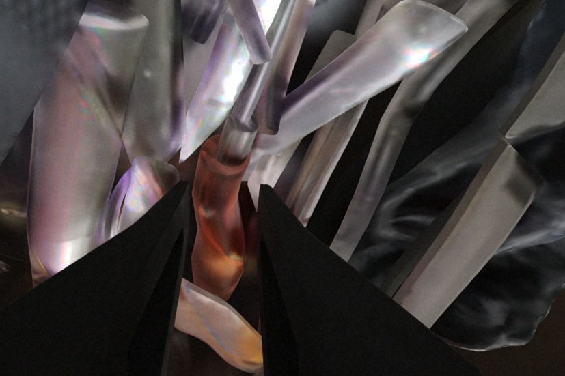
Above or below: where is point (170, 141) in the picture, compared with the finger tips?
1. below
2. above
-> 2
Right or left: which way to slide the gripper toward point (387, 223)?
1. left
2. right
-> 2
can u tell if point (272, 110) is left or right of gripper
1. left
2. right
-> 2
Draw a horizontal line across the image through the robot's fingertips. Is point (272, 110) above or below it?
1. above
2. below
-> 1
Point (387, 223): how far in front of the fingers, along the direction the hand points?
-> 2.2 cm.
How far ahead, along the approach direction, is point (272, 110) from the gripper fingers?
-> 1.0 cm.
